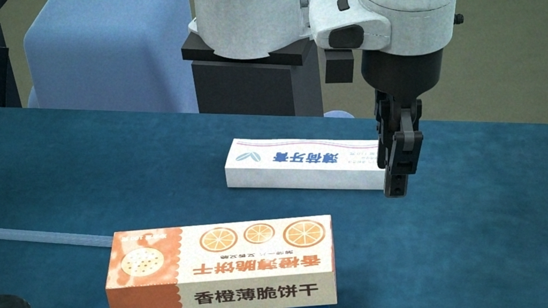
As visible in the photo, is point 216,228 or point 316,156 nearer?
point 216,228

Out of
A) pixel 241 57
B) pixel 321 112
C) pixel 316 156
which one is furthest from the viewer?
pixel 321 112

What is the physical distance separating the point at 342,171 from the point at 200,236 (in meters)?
0.24

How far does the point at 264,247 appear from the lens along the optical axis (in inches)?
51.11

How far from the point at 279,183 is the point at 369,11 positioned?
1.317 feet

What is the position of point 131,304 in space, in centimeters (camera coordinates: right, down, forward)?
(-14.1, 14.9, 128.4)

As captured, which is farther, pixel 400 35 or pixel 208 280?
pixel 208 280

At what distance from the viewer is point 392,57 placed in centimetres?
117.7

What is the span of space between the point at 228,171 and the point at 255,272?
0.887 ft

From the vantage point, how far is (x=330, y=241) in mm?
1295

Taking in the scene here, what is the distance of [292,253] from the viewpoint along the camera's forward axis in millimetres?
1286

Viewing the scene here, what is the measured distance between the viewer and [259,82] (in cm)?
176.3

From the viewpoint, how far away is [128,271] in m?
1.29

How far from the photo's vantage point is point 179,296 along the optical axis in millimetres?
1278

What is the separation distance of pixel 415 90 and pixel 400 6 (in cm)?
9.4

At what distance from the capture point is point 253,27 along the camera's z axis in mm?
1726

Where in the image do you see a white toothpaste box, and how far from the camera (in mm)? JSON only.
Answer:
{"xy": [273, 158], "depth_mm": 1522}

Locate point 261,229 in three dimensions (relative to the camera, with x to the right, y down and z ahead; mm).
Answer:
(-13, 76, 1322)
